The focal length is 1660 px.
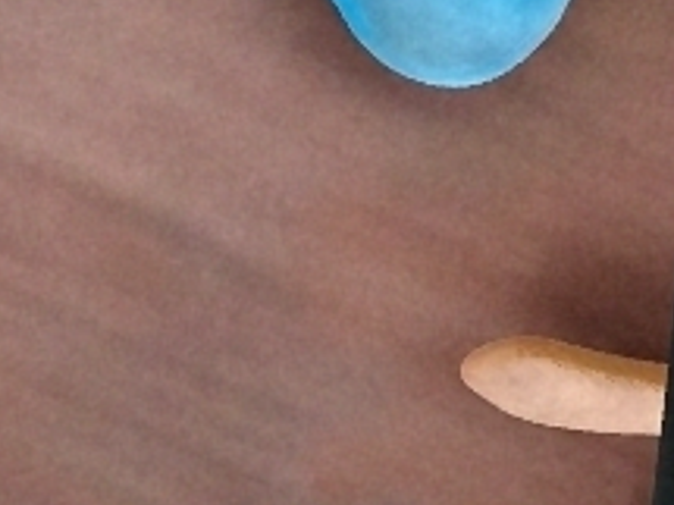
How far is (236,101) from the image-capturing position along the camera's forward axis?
13.7cm

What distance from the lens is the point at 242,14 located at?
133mm

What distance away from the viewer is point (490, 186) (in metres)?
0.140

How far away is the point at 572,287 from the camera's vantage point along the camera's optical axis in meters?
0.145

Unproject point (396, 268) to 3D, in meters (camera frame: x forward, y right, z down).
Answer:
(0.144, 0.005, 0.001)

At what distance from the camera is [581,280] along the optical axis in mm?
145

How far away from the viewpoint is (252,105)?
0.137 meters

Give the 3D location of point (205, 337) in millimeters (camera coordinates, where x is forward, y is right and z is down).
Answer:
(148, -12, 7)

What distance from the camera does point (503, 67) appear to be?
0.119 metres

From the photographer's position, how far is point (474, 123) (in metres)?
0.138

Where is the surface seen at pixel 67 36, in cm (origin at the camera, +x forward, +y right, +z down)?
(13.4, -2.2, -1.8)

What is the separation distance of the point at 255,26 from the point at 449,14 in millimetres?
25

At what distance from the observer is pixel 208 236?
0.469ft
